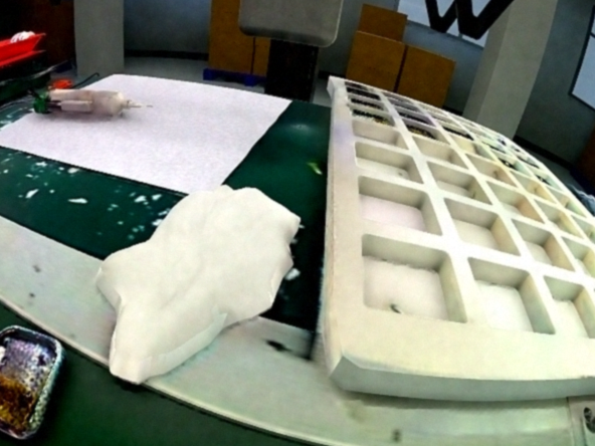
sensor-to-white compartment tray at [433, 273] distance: 16.8 cm.
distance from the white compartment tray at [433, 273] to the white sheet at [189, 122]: 25.6 cm.
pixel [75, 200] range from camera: 17.8 cm.
